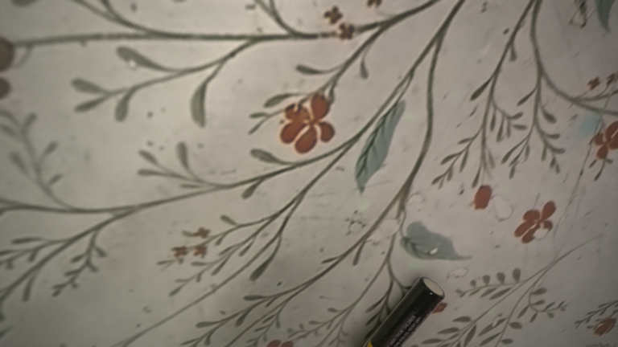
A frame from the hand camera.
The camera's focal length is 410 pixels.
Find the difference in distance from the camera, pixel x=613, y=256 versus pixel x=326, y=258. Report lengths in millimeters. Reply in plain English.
The gap is 38 millimetres.

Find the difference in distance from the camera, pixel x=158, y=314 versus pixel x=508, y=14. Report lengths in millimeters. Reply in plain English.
The gap is 20 millimetres.

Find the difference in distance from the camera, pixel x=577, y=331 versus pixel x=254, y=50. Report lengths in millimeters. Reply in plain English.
The gap is 97 millimetres.

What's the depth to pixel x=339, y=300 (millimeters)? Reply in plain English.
It's 142 millimetres away.

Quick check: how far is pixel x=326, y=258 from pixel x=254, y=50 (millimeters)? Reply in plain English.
It's about 69 millimetres.

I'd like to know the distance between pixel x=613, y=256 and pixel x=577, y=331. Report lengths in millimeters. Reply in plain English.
My estimate is 45 millimetres.

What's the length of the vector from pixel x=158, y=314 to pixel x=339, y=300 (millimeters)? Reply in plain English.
Best guess: 59 millimetres.

